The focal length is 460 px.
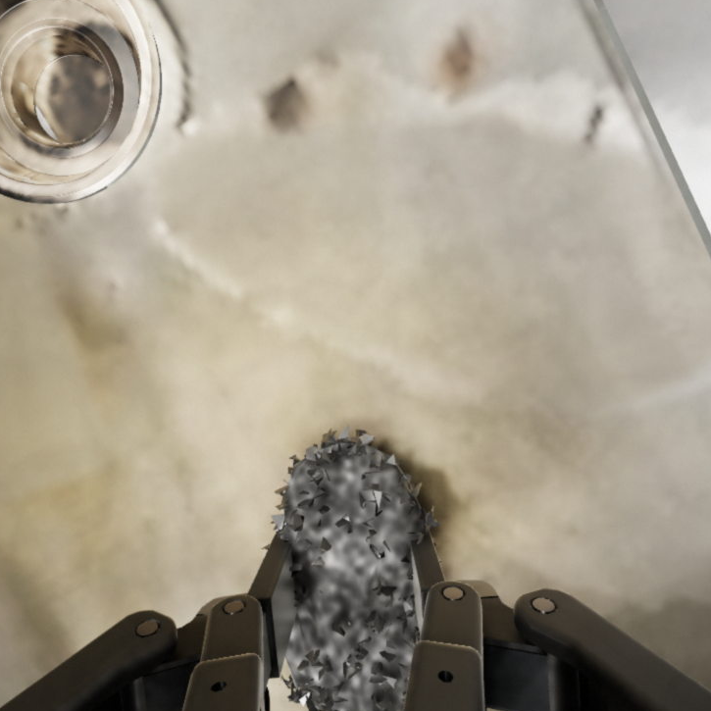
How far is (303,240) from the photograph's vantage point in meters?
0.15

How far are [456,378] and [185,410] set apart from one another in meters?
0.09

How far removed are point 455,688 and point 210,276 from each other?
0.414 feet

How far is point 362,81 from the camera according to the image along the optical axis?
0.14 m

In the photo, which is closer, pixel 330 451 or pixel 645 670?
pixel 645 670

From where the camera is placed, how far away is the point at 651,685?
75 millimetres

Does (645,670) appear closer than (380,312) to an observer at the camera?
Yes

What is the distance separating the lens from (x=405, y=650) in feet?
0.45

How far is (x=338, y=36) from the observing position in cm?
13.7

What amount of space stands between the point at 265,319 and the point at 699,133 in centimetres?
13.8

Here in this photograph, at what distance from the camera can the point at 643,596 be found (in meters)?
0.15

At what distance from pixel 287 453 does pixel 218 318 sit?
5.1cm

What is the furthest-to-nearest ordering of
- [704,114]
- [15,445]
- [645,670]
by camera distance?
[15,445] > [704,114] > [645,670]

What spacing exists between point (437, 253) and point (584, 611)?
3.93 inches

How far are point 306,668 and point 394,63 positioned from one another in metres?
0.18

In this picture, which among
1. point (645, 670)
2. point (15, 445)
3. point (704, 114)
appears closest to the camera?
point (645, 670)

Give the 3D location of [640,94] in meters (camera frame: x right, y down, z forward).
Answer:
(0.216, -0.197, 0.350)

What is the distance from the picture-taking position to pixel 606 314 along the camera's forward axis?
0.14m

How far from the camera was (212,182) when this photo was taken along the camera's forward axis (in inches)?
5.72

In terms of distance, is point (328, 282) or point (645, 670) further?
point (328, 282)

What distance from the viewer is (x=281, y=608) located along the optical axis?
124 mm

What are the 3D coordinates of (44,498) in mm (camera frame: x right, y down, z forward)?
(-110, 51, 162)

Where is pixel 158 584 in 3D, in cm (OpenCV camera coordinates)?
(-7.1, 8.2, 16.4)
